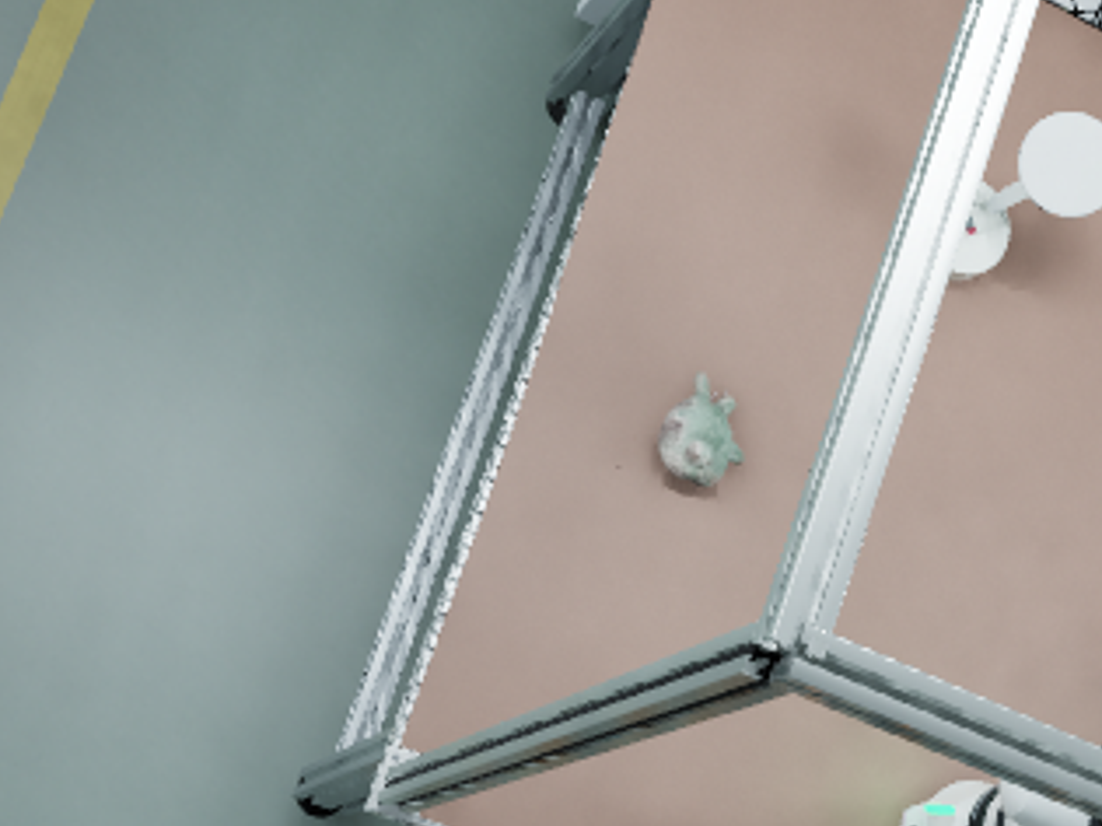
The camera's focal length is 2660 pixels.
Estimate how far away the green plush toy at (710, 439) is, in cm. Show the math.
Actual size ≈ 9.9 cm
Endpoints: (672, 411), (741, 462)
Apparent size = √((741 - 672)² + (462 - 411)²) = 86 px
Distance from the camera = focal length · actual size / apparent size = 2660 · 9.9 / 86 = 306.2 cm
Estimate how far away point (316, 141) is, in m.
3.609
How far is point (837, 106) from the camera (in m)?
3.118
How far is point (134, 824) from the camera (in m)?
3.432
